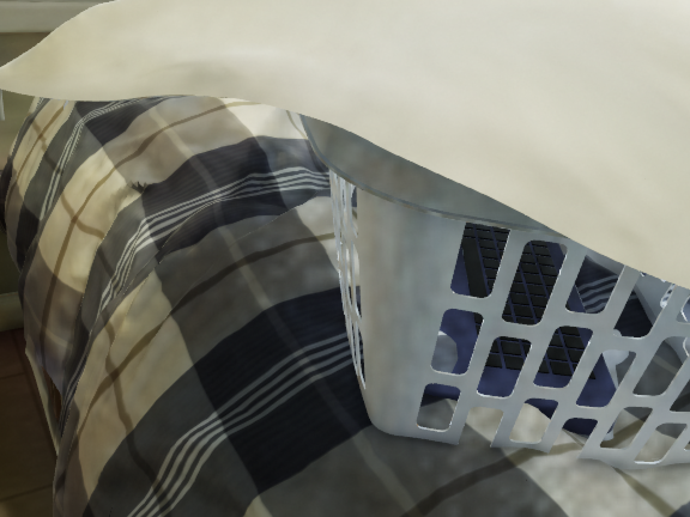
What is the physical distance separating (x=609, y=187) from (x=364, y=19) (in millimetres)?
158

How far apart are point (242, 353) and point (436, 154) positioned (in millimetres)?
373

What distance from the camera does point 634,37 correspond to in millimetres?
307

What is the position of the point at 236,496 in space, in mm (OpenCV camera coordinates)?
(-75, 165, 528)

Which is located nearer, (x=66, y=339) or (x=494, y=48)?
(x=494, y=48)

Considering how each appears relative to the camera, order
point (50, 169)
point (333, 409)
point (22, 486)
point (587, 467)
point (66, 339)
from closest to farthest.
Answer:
point (587, 467), point (333, 409), point (66, 339), point (50, 169), point (22, 486)

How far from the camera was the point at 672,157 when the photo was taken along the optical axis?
0.265 meters

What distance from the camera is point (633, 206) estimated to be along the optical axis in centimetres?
26.0

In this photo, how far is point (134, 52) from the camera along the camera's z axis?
0.387m

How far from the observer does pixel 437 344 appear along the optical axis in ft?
1.997

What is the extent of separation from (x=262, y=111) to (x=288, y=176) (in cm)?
11.9

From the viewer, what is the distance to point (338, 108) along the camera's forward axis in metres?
0.310

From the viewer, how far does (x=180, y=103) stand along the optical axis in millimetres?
964

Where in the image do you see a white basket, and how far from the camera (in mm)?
(421, 263), 420 mm

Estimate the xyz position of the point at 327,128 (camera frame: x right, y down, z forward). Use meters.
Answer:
(-0.009, -0.068, 0.398)

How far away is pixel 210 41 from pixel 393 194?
119 millimetres

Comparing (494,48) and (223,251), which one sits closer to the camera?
(494,48)

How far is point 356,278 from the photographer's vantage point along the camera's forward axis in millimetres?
698
